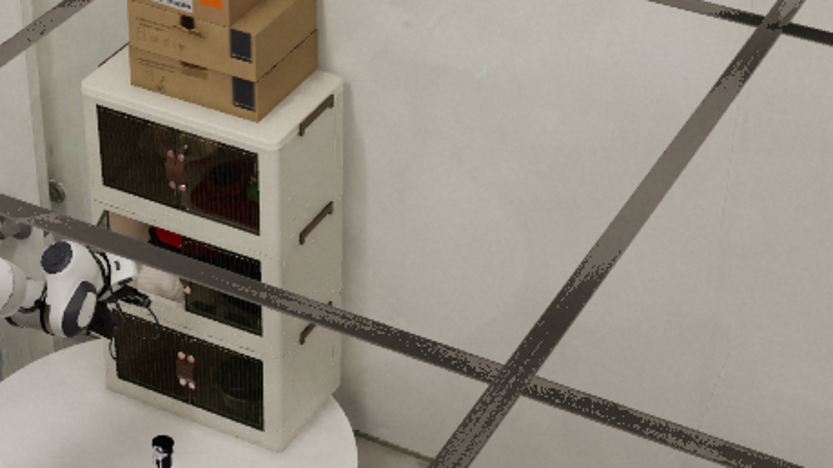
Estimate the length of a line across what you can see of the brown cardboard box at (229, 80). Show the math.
Physical size ≈ 35.4 cm
Opposite edges: (141, 87), (311, 74)
Size in the image = √((311 − 141)² + (87 − 74)²) = 170 px
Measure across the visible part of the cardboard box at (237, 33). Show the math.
Physical size ≈ 37.3 cm
Opposite edges: (138, 47), (317, 23)
Size in the image = √((317 − 138)² + (47 − 23)²) = 181 px
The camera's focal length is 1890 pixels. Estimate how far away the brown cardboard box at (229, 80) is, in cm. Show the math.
Depth = focal length × physical size / size in the image = 1890 × 35.4 / 170 = 393.6 cm
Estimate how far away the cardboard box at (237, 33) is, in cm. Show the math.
Depth = focal length × physical size / size in the image = 1890 × 37.3 / 181 = 389.5 cm
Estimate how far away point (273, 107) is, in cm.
382.9
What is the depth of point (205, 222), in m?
3.94
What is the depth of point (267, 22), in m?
3.71
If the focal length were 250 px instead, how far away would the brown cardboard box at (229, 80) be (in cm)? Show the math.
Depth = focal length × physical size / size in the image = 250 × 35.4 / 170 = 52.1 cm
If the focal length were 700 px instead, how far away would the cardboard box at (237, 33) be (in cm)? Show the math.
Depth = focal length × physical size / size in the image = 700 × 37.3 / 181 = 144.3 cm
